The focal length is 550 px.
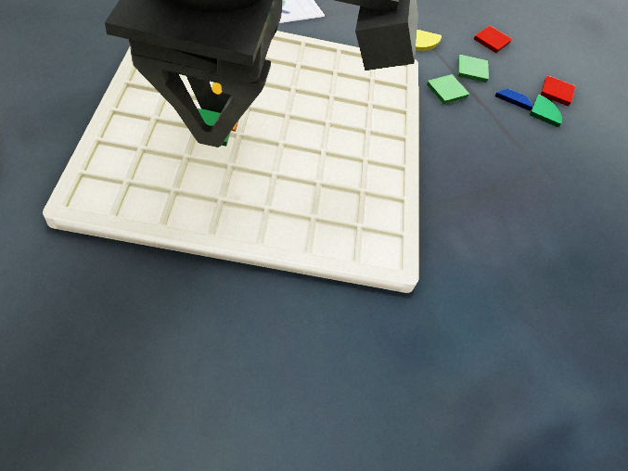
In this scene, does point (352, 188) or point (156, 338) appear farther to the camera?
point (352, 188)

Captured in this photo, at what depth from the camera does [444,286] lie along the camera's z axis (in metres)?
0.33

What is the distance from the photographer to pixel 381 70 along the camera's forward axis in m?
0.43

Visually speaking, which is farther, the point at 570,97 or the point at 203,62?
the point at 570,97

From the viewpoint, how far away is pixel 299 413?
10.86 inches

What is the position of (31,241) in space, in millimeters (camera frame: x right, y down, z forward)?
(-161, 3, 310)

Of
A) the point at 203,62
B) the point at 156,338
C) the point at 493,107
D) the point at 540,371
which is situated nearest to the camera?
the point at 203,62

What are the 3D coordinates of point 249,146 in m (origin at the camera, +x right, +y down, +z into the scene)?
(-0.044, -0.060, 0.366)

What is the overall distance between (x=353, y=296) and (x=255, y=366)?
0.235ft

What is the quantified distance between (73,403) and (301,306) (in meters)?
0.13

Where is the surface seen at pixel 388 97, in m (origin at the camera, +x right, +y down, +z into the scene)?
(0.056, -0.104, 0.415)

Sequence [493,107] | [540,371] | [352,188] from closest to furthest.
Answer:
1. [540,371]
2. [352,188]
3. [493,107]

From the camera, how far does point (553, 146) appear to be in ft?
1.38

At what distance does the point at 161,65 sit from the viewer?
10.52 inches

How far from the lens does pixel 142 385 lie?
27.3 centimetres

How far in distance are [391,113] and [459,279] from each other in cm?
13.9

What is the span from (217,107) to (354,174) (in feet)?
0.33

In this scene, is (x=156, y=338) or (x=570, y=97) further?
(x=570, y=97)

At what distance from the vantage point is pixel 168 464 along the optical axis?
25.4 centimetres

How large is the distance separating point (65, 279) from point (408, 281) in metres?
0.19

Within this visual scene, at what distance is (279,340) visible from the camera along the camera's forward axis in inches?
11.70

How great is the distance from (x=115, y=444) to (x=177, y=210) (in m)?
0.14

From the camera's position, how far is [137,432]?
0.852 feet
